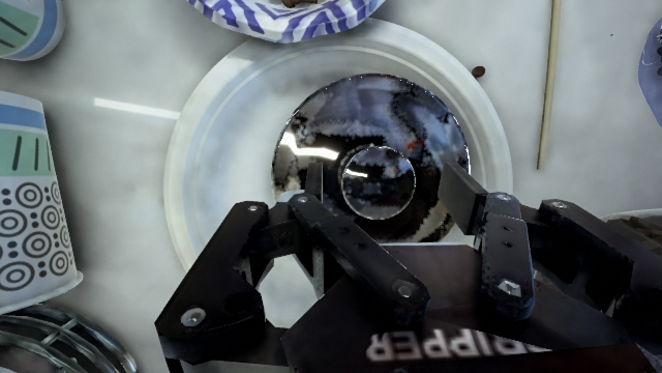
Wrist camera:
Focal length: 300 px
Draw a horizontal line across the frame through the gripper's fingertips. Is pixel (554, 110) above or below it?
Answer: above
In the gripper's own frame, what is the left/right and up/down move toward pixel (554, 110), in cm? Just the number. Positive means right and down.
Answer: [13.2, -2.2]
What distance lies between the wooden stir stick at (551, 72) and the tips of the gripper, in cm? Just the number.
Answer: 14.6
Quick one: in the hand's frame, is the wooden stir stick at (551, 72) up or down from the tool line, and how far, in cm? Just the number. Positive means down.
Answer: -4.6
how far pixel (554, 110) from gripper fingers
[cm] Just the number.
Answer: 14.5
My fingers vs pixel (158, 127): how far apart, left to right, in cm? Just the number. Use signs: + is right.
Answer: -14.2
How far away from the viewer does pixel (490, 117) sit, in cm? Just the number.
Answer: 19.0
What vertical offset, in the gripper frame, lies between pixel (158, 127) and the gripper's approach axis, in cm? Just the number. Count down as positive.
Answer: -1.3
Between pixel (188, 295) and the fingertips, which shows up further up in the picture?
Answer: the fingertips
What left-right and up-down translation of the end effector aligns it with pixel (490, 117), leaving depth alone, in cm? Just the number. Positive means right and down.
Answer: [7.4, -2.3]
